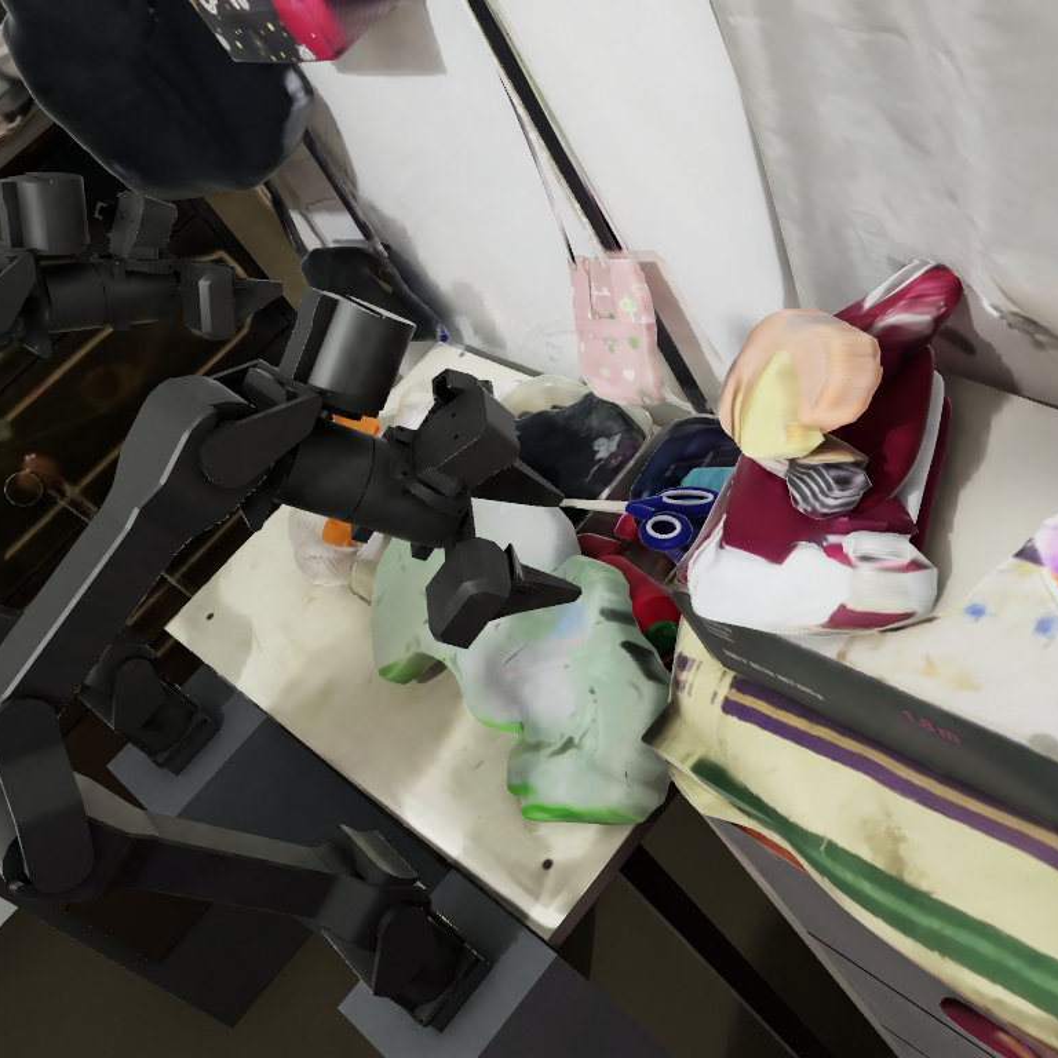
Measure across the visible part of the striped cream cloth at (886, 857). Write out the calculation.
True span ≈ 11.0 cm
Endpoints: (854, 917), (936, 768)
Apparent span = √((936 - 854)² + (917 - 768)²) = 170 px
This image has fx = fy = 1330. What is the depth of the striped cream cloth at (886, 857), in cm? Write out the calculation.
Distance = focal length · true span / apparent span = 1330 · 11.0 / 170 = 86.1 cm
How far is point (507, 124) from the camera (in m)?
1.153
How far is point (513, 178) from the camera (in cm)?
122.7
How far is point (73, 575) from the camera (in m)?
0.735
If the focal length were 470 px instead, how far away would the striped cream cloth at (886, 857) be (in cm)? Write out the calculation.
Distance = focal length · true span / apparent span = 470 · 11.0 / 170 = 30.4 cm
